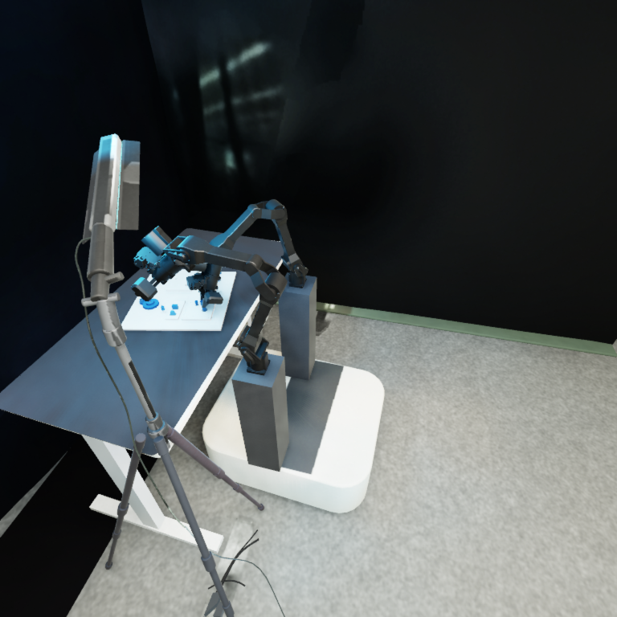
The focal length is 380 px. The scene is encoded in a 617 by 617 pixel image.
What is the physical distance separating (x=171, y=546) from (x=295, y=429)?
0.717 metres

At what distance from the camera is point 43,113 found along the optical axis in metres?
1.535

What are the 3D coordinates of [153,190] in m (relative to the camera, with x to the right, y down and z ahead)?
(-0.939, -0.711, 2.287)

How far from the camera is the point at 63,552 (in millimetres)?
1614

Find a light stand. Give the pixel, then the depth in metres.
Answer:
(110,153), 0.996 metres

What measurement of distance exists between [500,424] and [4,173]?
8.468 ft

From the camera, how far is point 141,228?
2243 mm

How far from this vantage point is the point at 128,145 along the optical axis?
1.070m

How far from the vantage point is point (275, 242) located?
1932mm

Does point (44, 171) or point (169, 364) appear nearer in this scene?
point (169, 364)

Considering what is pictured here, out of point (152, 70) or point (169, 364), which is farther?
point (152, 70)

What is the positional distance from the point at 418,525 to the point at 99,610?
133.6 centimetres

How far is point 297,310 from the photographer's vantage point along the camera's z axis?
1666mm

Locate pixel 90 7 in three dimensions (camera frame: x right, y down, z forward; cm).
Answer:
(-95.8, -132.1, 166.2)

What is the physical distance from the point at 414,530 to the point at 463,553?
21.3 centimetres

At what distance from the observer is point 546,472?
1889 millimetres

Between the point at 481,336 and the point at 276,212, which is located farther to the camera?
the point at 481,336

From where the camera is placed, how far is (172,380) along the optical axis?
124.3 cm
